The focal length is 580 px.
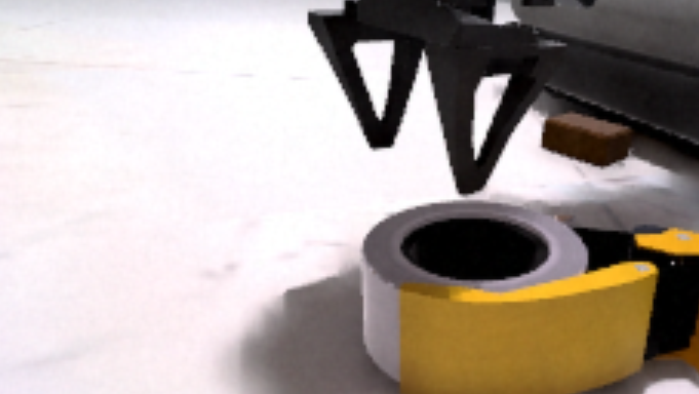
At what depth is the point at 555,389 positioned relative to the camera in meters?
0.242

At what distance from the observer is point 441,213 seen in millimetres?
310

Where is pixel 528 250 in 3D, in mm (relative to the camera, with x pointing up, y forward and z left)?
(-28, 287, -94)

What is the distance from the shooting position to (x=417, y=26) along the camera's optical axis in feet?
0.748

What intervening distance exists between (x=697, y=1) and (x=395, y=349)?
438 mm

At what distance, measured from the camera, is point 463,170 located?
25.6cm

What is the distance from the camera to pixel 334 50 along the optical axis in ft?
0.968

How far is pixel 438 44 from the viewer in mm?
217

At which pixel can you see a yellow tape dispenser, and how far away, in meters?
[454,315], 0.230 meters

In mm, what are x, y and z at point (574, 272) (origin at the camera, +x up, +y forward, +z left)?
(-34, 244, -102)

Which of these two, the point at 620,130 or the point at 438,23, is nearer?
the point at 438,23

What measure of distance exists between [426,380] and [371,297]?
1.74 inches

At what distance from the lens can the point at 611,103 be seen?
58.0cm

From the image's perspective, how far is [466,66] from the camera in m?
0.213

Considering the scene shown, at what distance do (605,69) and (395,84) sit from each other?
1.208 ft

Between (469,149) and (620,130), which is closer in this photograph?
(469,149)

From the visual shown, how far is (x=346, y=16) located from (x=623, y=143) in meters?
0.357
